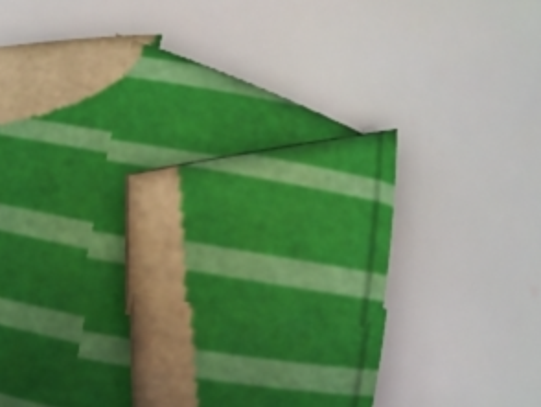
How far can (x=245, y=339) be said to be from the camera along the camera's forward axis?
0.119 meters

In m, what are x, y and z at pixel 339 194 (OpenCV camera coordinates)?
(0.019, -0.003, 0.132)

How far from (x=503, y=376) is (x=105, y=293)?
0.128 metres

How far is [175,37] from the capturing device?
14.2cm

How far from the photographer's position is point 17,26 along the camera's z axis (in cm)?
13.3

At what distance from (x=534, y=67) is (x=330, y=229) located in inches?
4.61

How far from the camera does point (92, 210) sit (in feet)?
0.399

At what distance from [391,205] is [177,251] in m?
0.061

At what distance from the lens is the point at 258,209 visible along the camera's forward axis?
0.126m

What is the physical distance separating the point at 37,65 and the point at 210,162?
0.196 feet

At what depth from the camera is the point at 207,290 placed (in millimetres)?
119

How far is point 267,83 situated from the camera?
14.5cm

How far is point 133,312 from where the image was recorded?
0.115m

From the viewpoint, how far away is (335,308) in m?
0.126

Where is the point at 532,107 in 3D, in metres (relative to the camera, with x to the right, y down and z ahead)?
(0.101, -0.037, 0.166)

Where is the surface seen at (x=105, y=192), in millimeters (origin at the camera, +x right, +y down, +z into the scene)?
(-43, -3, 123)
